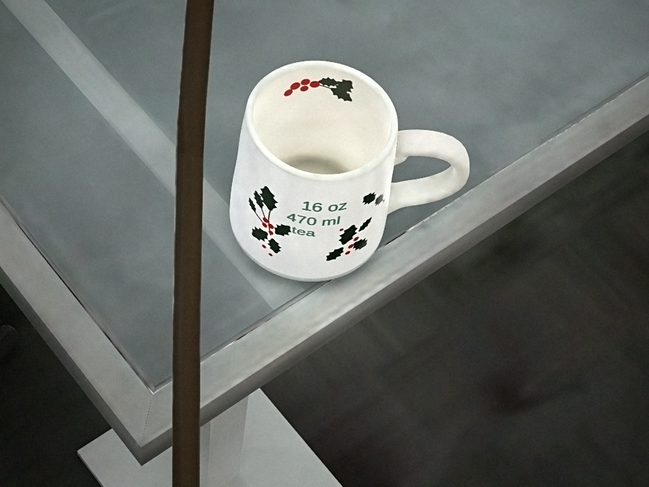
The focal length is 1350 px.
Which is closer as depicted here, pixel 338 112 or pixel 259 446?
pixel 338 112

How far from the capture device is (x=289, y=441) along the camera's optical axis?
195.3 cm

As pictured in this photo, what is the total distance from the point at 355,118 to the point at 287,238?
90 millimetres

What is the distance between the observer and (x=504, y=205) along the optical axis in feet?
2.922

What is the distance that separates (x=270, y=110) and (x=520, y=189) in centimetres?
18.6

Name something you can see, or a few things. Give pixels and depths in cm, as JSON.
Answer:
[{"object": "white mug", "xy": [324, 181], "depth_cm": 75.7}]

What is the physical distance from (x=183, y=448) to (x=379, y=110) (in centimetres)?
61.4

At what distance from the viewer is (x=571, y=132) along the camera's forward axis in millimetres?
931

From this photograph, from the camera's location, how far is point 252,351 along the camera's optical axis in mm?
812

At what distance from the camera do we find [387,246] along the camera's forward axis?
0.864 meters

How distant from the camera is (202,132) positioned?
20.2 centimetres

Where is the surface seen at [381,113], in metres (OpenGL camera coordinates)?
(0.034, 0.077, -0.805)

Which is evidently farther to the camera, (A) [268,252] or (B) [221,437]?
(B) [221,437]

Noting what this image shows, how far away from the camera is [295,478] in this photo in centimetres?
192.2

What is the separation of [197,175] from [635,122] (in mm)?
780

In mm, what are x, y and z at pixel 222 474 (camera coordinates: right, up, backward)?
(-141, -318, -1868)

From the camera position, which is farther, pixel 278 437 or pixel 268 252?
pixel 278 437

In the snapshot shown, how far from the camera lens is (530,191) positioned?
899 millimetres
